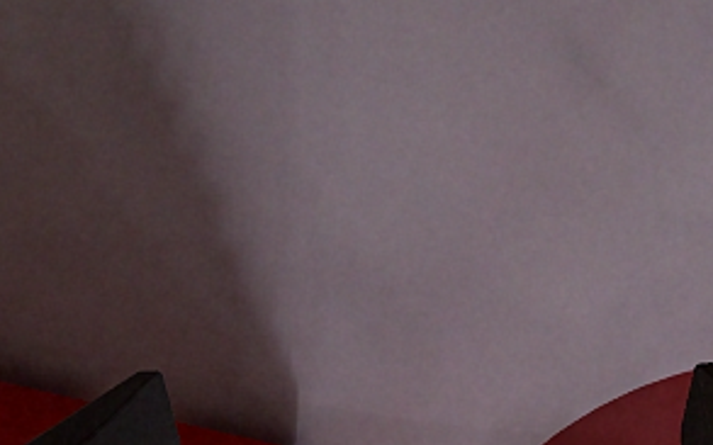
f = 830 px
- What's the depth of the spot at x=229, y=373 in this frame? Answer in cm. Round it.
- 25 cm
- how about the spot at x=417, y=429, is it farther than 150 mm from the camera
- Yes
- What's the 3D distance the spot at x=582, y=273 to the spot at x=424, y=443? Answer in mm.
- 74 mm
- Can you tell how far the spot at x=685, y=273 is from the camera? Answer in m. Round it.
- 0.23 m
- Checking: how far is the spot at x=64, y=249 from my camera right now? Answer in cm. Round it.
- 23 cm
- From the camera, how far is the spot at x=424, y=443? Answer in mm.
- 254 mm
